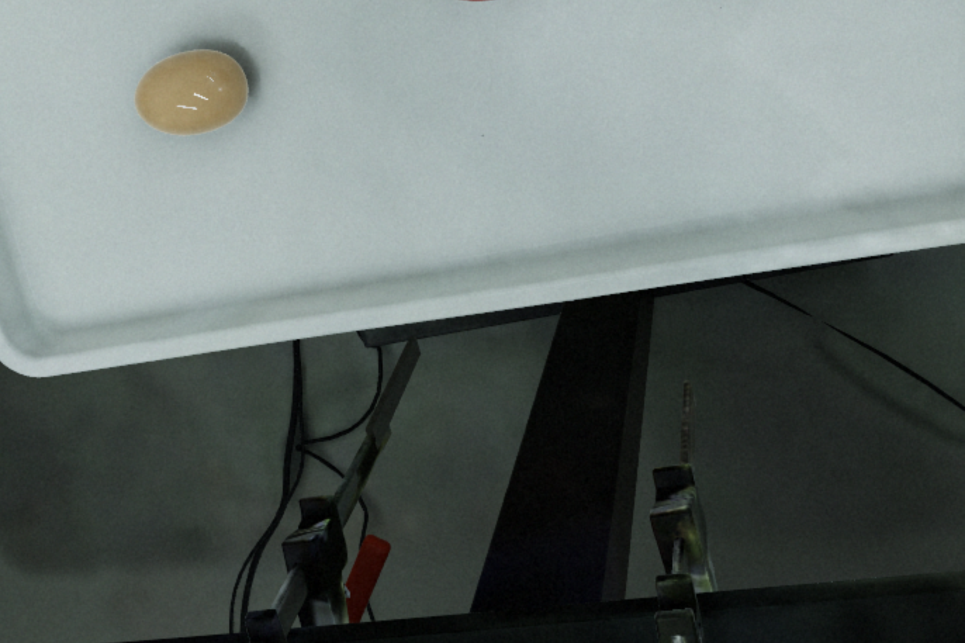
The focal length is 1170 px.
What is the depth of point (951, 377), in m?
1.34
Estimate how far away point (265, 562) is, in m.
1.61
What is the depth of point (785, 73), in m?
0.58
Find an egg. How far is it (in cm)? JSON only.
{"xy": [199, 100], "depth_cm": 60.5}
